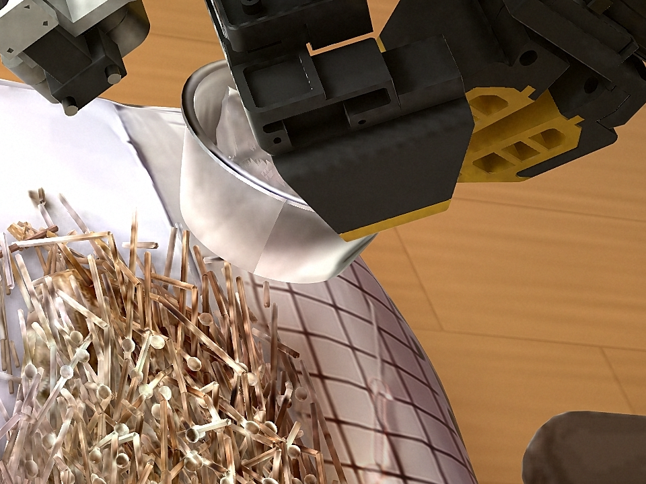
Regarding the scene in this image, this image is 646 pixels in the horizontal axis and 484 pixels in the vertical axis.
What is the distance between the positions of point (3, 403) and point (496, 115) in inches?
7.15

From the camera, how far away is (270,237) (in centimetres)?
95.8

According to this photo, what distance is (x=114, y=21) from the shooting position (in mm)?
916

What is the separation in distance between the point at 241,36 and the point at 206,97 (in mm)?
112

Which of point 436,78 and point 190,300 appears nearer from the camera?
point 436,78

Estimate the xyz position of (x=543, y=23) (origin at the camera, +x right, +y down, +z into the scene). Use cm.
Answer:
(6.7, -6.7, 92.7)

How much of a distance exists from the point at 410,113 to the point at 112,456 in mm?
145

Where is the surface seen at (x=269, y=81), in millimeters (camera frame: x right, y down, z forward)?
(-16, -47, 888)

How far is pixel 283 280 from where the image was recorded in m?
0.974

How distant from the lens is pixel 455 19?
3.141 ft

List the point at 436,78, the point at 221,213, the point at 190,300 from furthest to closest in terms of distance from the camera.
the point at 190,300
the point at 221,213
the point at 436,78

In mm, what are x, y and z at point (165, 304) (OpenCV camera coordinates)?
(-51, 20, 989)

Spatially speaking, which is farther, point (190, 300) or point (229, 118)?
point (190, 300)

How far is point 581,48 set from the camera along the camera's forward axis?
3.083 ft

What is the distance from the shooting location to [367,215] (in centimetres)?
91.1

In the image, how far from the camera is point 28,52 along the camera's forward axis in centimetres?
89.6

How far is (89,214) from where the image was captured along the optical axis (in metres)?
1.055

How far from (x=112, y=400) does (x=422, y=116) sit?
14.9cm

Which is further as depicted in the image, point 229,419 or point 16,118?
point 16,118

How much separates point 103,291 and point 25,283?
0.026 meters

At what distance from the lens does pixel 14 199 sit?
1.044 m

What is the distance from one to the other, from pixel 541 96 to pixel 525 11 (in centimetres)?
5.8

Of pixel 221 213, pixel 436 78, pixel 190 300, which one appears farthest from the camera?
pixel 190 300
